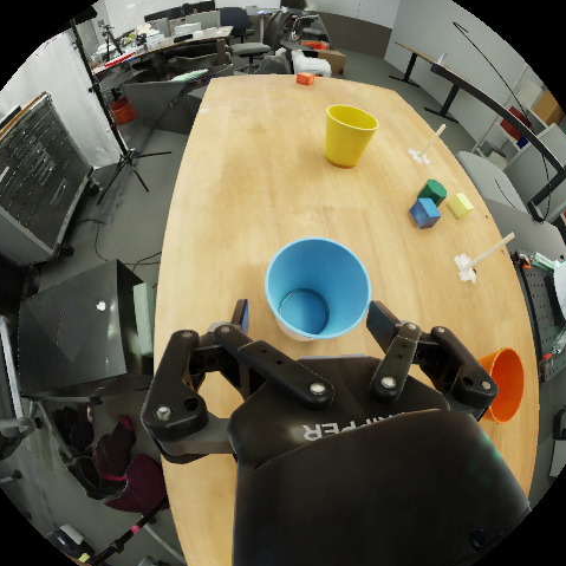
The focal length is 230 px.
[request] Is the yellow block @ (455, 206) out past 15 centimeters from the camera?
[reply] yes
[request] How far from the blue cube @ (423, 214) is the green octagonal block @ (436, 195) in cm? Digits only.
[reply] 4.8
[request] What's the distance from my viewpoint to the green octagonal block @ (436, 195) in cm? Digits only.
[reply] 28.4
[request] What's farther from the viewpoint: the blue cup @ (324, 293) or the blue cube @ (423, 214)?
[reply] blue cube
[request] Tell me which of pixel (421, 142) and the taped upright stick @ (467, 274) sits nearer to the lens.
[reply] taped upright stick @ (467, 274)
[request] Compute the depth difference, pixel (463, 206) minus pixel (369, 338). Report lengths in cm. Digits only.
[reply] 6.1
[request] How much distance lies between pixel (369, 338) and pixel (349, 234), point to point in cm? Digits only.
[reply] 13.0
